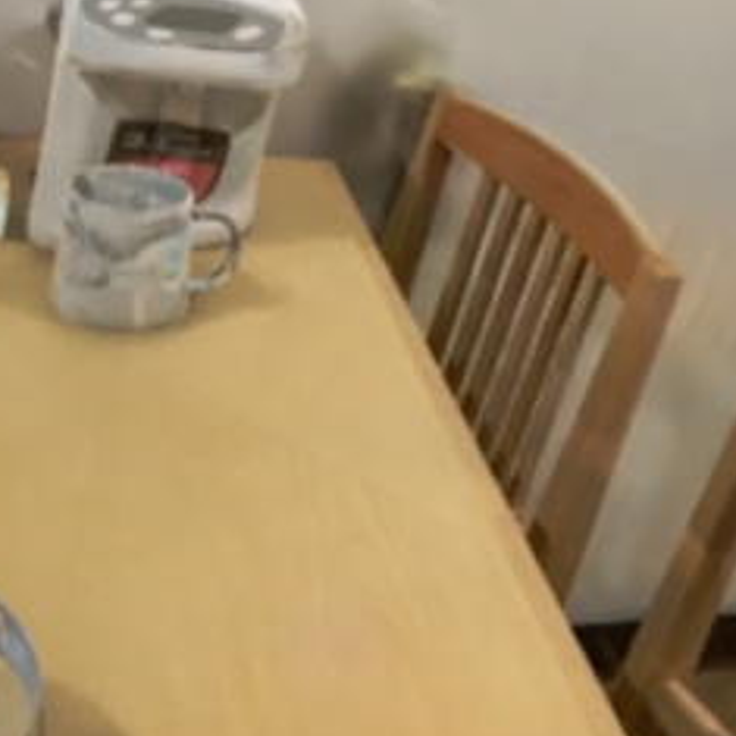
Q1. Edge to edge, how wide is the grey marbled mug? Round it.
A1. Looks like 0.14 m.

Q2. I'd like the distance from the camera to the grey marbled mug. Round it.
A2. 0.99 m or so.

